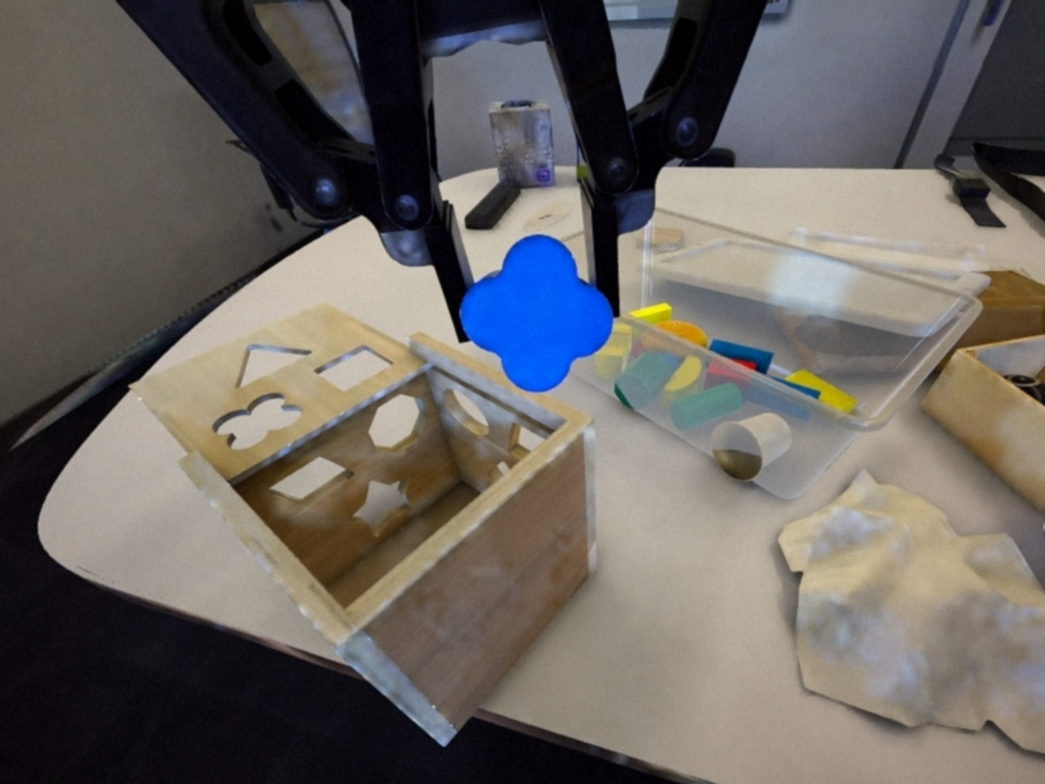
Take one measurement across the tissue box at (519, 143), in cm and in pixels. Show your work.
Real size ~ 11.3 cm
Edges: (494, 146), (551, 141)
Size in pixels = sqrt((551 - 494)**2 + (146 - 141)**2) = 57 px
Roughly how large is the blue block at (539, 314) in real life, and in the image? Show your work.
Real size ~ 3.9 cm
Edges: (496, 270), (581, 357)
Size in pixels = sqrt((581 - 496)**2 + (357 - 270)**2) = 122 px
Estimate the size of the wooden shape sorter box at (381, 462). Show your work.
Real size ~ 27.8 cm
Edges: (238, 337), (555, 615)
Size in pixels = sqrt((555 - 238)**2 + (615 - 337)**2) = 422 px
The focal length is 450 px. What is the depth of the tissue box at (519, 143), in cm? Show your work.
Depth = focal length * real size / size in pixels = 450 * 11.3 / 57 = 89.2 cm
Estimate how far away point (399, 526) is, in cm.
33.2
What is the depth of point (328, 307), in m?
0.332
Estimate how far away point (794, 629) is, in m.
0.285
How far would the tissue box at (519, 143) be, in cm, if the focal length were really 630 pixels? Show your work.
Depth = focal length * real size / size in pixels = 630 * 11.3 / 57 = 124.9 cm
